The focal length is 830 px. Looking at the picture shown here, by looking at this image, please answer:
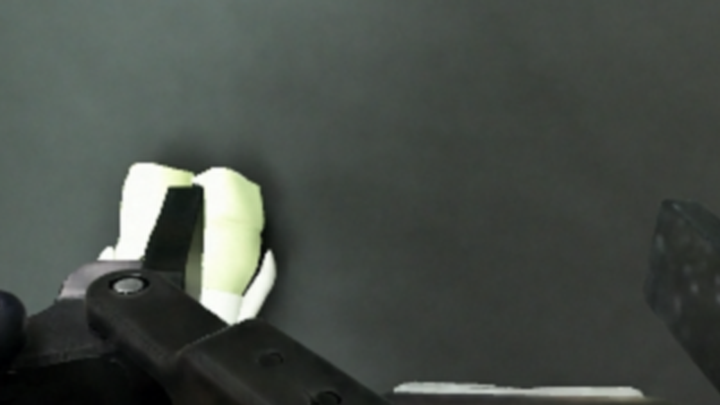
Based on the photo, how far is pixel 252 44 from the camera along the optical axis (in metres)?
0.26

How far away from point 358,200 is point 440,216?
0.078ft

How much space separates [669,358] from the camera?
9.01 inches

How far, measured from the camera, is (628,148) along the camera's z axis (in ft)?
0.80

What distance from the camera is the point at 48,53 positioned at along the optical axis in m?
0.26

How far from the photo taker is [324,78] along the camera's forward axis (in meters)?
0.25

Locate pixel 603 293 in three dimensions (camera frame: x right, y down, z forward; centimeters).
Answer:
(6.5, 2.4, 23.4)

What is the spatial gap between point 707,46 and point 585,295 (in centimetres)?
8.2

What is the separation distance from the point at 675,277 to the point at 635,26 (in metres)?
0.12

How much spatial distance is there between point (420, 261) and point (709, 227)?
3.91 inches

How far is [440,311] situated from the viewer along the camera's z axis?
23.4 cm

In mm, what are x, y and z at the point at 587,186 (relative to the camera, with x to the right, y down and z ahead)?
(63, -5, 241)

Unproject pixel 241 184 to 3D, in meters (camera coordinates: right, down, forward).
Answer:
(-0.033, -0.005, 0.224)

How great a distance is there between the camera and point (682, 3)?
0.25 metres

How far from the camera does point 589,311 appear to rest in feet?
0.76

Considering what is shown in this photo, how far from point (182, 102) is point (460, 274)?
0.324ft

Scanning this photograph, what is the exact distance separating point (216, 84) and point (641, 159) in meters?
0.13

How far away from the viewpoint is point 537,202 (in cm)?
24.1
